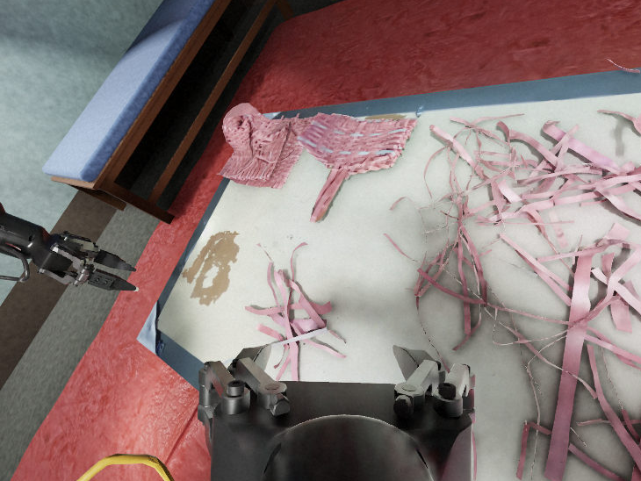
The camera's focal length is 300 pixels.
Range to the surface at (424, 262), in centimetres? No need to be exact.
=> The surface at (424, 262) sits about 38 cm away.
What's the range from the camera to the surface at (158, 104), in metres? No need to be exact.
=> Around 1.70 m.
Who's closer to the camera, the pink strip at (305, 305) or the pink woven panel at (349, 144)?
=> The pink strip is closest.
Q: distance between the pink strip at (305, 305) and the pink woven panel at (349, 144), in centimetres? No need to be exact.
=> Roughly 29 cm.
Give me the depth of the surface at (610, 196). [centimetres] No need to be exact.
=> Roughly 30 cm.
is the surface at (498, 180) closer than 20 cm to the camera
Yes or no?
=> No.
